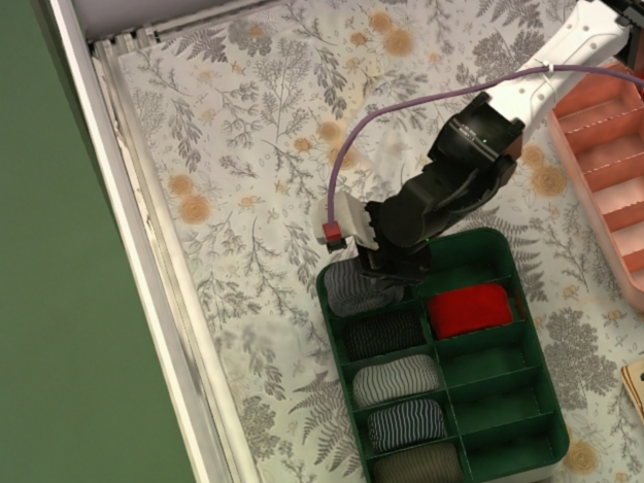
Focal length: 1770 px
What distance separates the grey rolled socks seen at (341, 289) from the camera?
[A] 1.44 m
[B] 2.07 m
B
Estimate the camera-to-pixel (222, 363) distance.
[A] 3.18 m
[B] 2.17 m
B
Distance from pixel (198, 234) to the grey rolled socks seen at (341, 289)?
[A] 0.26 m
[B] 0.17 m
A
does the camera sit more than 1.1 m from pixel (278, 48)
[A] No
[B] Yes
B
